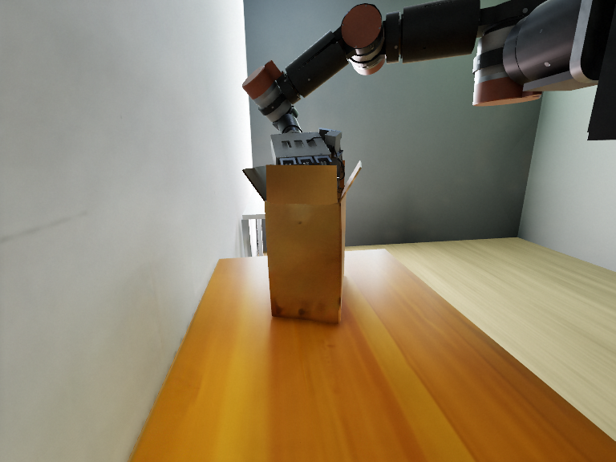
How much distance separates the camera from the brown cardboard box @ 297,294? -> 52.2 centimetres
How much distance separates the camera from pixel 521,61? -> 50.7 centimetres
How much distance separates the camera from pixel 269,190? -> 48.5 centimetres
